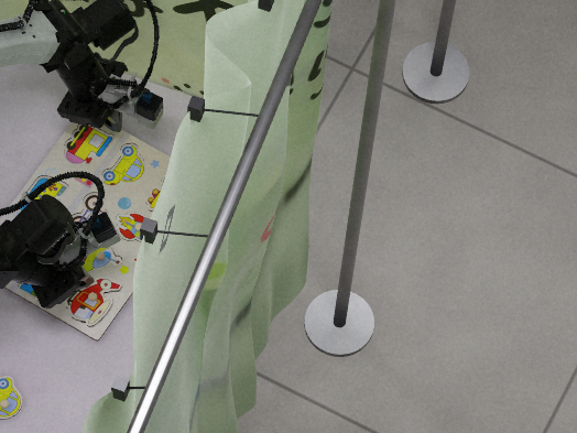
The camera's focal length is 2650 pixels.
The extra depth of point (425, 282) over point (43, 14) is 1.03 m.
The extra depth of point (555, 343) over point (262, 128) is 1.83 m.
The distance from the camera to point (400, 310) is 4.57 m.
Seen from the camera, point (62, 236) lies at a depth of 3.61 m.
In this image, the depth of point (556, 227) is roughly 4.65 m.
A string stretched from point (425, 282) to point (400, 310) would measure 0.07 m.
